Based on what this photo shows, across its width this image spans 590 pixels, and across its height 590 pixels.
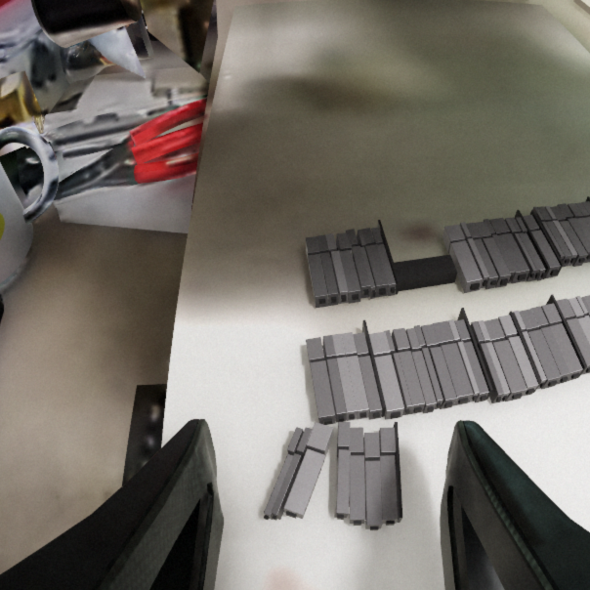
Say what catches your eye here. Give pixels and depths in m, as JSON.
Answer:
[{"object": "red-handled pliers", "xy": [131, 158], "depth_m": 0.356}]

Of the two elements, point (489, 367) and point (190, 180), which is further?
point (190, 180)

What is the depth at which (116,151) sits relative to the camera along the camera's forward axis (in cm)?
36.3

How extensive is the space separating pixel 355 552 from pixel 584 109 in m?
0.212

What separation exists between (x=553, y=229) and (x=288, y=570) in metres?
0.128

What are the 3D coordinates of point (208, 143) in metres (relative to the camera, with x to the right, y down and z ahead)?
(-0.035, -0.061, 0.197)

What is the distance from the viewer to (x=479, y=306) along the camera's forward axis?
0.142m

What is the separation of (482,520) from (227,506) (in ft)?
0.216

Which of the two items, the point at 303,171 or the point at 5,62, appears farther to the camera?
the point at 5,62

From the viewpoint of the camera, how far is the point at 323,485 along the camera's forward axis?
0.379 feet

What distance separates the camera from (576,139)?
0.613 ft

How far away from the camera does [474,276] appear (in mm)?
140

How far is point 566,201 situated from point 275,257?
0.107 meters

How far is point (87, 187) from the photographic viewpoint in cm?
34.1

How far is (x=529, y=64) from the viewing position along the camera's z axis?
0.226m

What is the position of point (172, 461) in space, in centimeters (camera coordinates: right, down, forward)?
(-2.0, 2.7, 7.8)

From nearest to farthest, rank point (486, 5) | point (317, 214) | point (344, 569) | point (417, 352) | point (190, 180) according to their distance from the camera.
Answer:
point (344, 569), point (417, 352), point (317, 214), point (486, 5), point (190, 180)

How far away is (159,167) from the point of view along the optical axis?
0.334 meters
